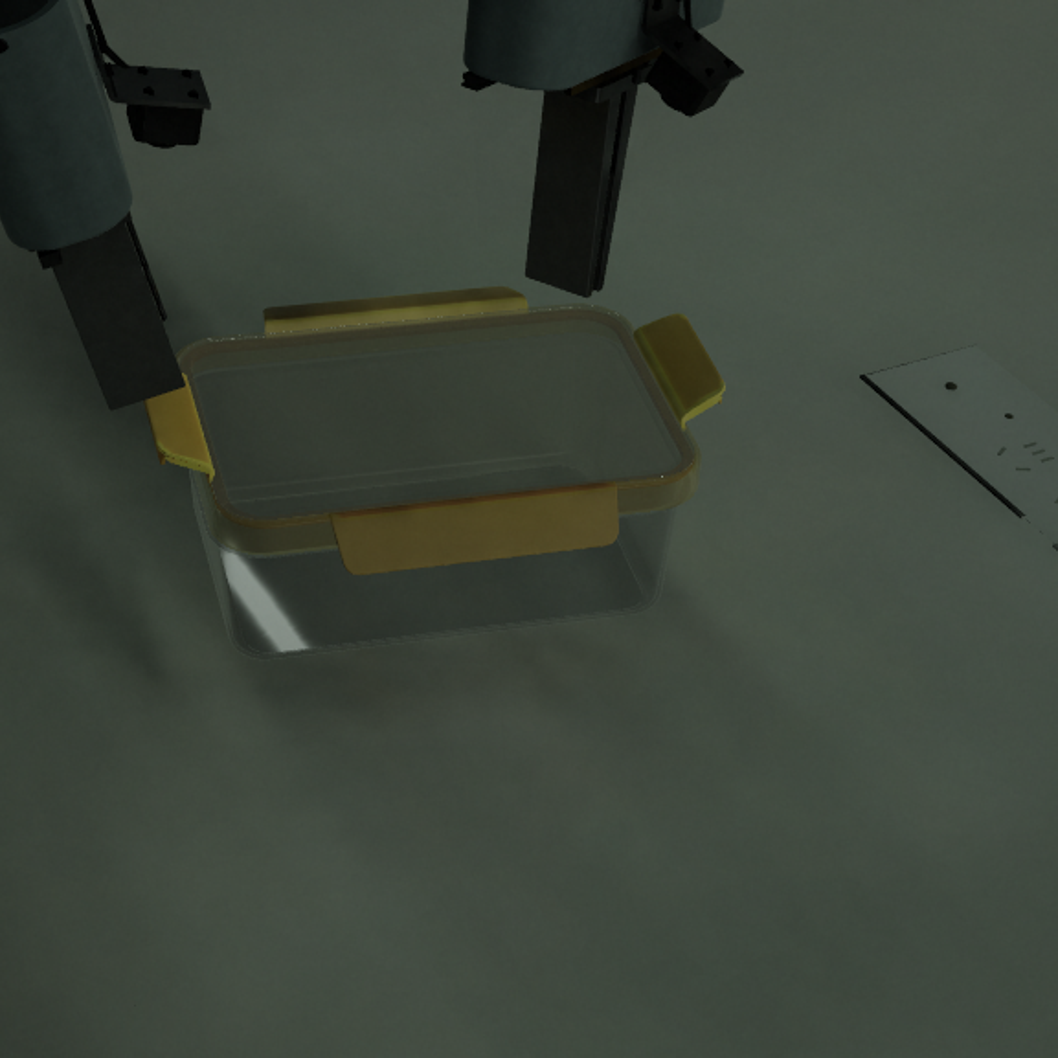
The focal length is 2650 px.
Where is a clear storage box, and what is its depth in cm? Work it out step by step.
Location: (564, 401)
Endpoints: (158, 455), (721, 403)
Size in pixels = √((721 - 158)² + (455 - 403)²) = 565 px
Actual size ≈ 22.5 cm
Depth = focal length · actual size / size in pixels = 2650 · 22.5 / 565 = 105.5 cm
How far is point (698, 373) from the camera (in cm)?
107.9
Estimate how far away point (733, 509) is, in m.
1.16
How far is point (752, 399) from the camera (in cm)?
122.9
